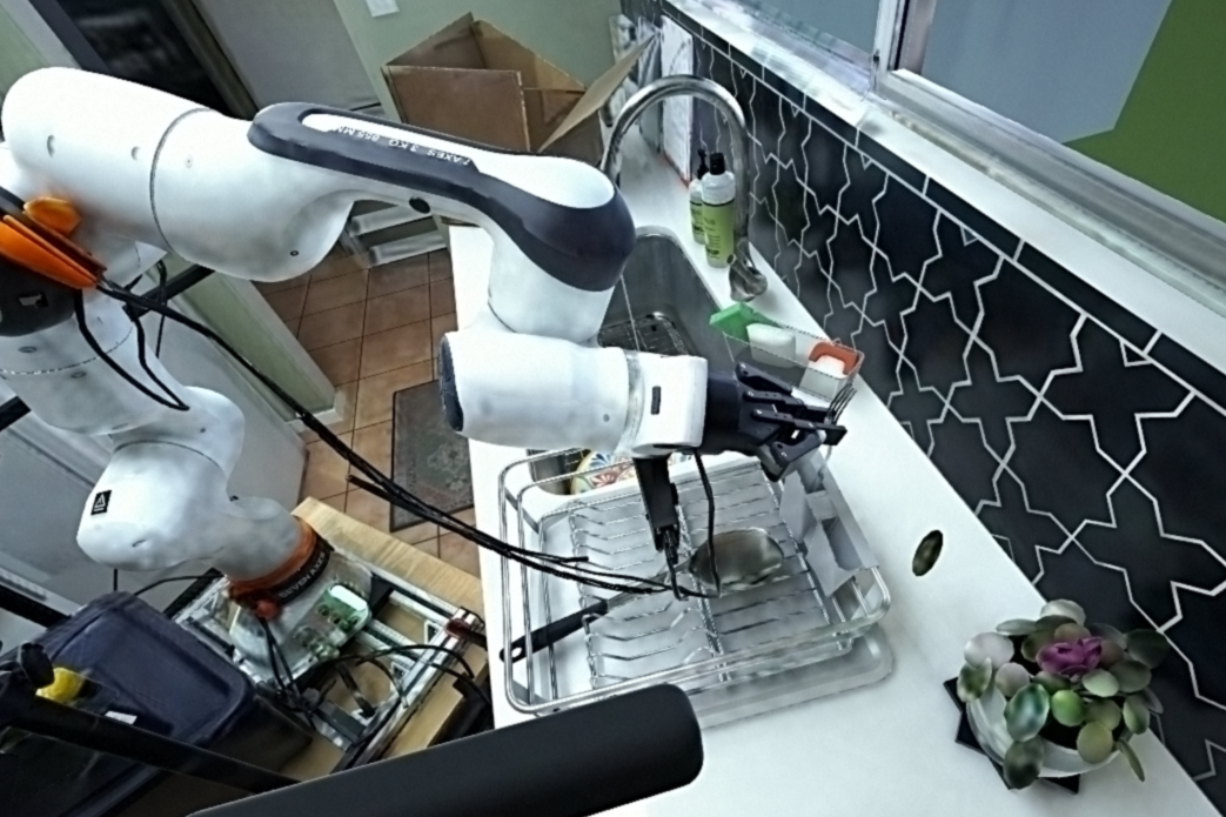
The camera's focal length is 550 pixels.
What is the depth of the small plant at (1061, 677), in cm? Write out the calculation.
Physical span ≈ 15.4 cm
Opposite edges: (1051, 776), (1070, 600)
Span in pixels = √((1070 − 1051)² + (776 − 600)²) = 177 px
Distance from the camera = focal length × physical span / span in pixels = 550 × 15.4 / 177 = 47.9 cm
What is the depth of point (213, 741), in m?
0.664
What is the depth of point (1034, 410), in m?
0.569
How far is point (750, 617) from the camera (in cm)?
66.5
